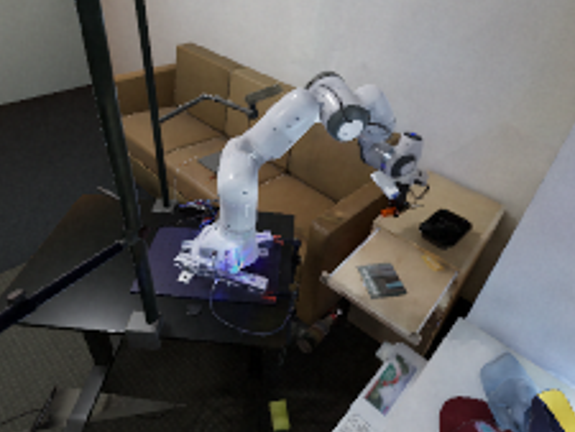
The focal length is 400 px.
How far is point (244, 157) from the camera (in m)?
1.096
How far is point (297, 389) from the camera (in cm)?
180.1
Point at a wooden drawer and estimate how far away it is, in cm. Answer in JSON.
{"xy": [420, 290], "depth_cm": 142.9}
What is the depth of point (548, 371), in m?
1.121
